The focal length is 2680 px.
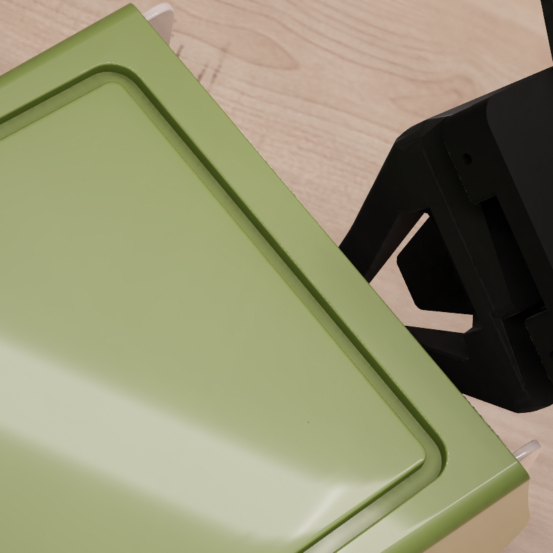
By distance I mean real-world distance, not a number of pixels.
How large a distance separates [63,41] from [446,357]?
111 mm

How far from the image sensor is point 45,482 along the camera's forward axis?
0.545 metres

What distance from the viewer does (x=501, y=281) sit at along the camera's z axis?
0.576m

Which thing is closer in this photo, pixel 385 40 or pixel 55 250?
pixel 55 250

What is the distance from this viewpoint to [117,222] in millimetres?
578

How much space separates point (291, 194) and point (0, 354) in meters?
0.078

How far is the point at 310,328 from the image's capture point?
22.70 inches

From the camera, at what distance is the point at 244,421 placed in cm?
56.2

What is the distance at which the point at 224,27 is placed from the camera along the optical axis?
767 millimetres

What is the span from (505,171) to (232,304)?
0.067m

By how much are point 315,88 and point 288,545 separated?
23.9 cm

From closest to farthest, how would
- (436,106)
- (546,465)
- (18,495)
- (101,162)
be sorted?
1. (18,495)
2. (101,162)
3. (546,465)
4. (436,106)

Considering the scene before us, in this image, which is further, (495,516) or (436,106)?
(436,106)

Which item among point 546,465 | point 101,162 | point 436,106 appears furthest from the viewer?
point 436,106

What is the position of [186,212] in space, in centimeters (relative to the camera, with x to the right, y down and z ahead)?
(-1.9, -1.4, 58.3)

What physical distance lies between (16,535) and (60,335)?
0.047m

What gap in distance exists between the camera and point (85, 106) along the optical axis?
590 millimetres

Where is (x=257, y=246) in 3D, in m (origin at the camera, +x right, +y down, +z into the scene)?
(-0.004, -0.006, 0.587)

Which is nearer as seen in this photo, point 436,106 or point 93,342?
point 93,342

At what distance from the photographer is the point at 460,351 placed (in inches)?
23.71

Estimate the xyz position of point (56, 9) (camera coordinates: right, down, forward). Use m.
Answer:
(-0.062, -0.075, 0.756)

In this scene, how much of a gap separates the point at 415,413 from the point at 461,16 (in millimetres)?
240

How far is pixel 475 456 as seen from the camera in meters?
0.571
